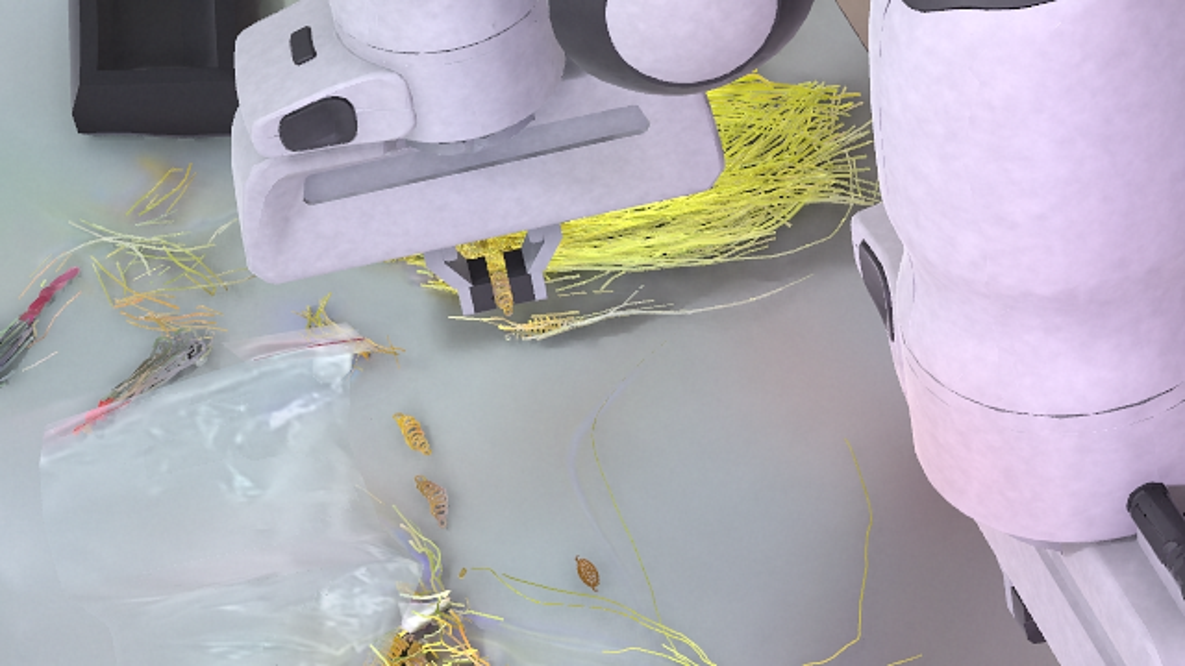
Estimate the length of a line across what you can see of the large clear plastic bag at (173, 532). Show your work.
Physical size ≈ 13.2 cm
Opposite edges: (54, 559), (366, 490)
Size in pixels = √((366 - 54)² + (559 - 490)²) = 320 px
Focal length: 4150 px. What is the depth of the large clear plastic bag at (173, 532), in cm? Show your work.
Distance = focal length · physical size / size in pixels = 4150 · 13.2 / 320 = 171.2 cm
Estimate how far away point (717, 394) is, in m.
1.749
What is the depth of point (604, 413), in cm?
175.1
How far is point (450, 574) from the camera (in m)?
1.692
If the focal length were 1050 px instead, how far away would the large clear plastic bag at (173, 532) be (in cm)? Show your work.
Distance = focal length · physical size / size in pixels = 1050 · 13.2 / 320 = 43.3 cm
